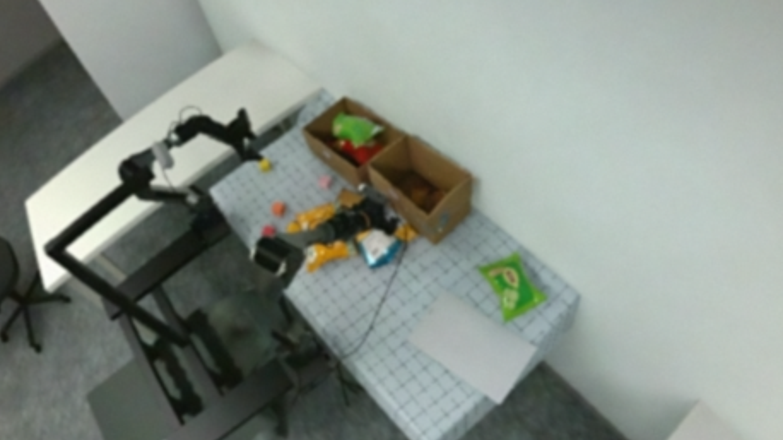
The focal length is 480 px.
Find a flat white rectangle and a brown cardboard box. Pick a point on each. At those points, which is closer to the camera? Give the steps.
Flat white rectangle: at (482, 346), depth ≈ 128.9 cm
Brown cardboard box: at (412, 161), depth ≈ 163.1 cm
Compare the depths: 128.9 < 163.1
Answer: flat white rectangle
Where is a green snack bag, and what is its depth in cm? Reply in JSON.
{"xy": [520, 290], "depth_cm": 128.5}
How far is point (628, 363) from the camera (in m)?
1.295
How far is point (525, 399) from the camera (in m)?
1.864
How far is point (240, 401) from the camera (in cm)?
128.2
